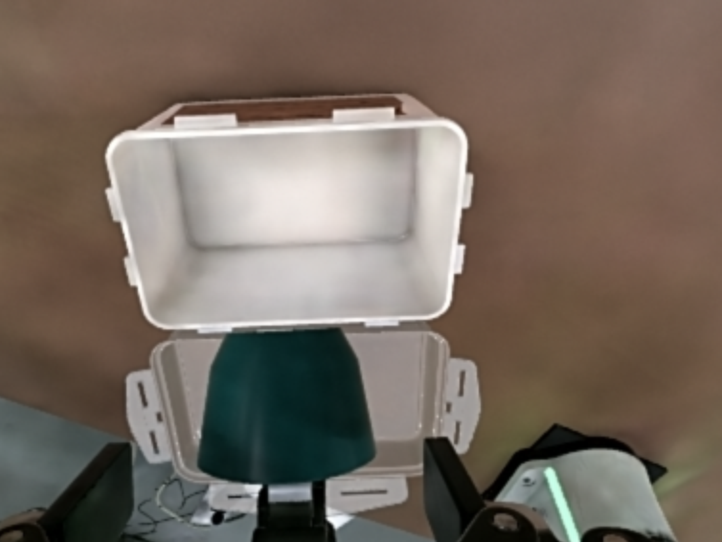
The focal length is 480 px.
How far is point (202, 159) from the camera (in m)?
0.399
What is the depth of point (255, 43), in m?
0.361
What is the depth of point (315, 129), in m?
0.281
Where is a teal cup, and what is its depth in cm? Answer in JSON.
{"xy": [274, 424], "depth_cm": 14.9}
